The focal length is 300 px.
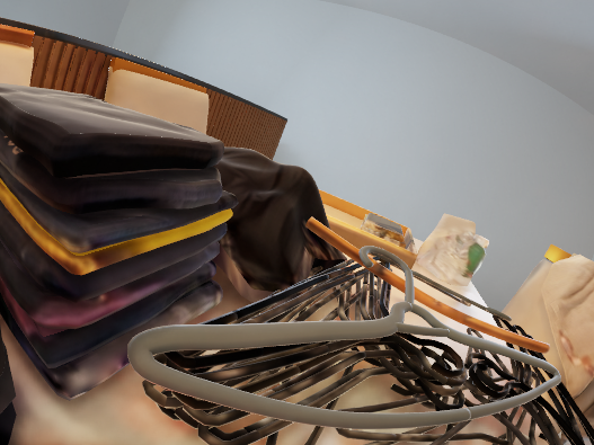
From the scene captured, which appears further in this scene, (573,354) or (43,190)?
(573,354)

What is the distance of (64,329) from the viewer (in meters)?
0.128

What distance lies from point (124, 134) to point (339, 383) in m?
0.241

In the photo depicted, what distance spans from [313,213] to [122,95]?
56.8cm

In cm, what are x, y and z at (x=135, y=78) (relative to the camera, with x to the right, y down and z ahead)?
(-40.3, -36.2, 61.6)

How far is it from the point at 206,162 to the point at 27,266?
145mm

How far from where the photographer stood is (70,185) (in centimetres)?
11.2

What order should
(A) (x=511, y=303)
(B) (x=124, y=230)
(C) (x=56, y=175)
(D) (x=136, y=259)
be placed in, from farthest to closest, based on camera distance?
(A) (x=511, y=303), (D) (x=136, y=259), (B) (x=124, y=230), (C) (x=56, y=175)

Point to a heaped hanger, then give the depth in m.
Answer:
(221,374), 0.142 m

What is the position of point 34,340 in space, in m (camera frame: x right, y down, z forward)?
(-0.146, 0.069, 0.113)

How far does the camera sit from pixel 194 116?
34.14 inches

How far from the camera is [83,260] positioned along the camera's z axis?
117 mm

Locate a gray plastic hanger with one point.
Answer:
(256, 339)

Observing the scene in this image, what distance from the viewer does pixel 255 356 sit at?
0.527ft

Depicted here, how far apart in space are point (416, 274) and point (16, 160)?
0.450 m

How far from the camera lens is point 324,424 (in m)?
0.124

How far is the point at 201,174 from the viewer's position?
0.701 feet

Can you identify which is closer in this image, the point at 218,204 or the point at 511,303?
the point at 218,204

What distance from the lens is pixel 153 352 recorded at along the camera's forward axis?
0.125m
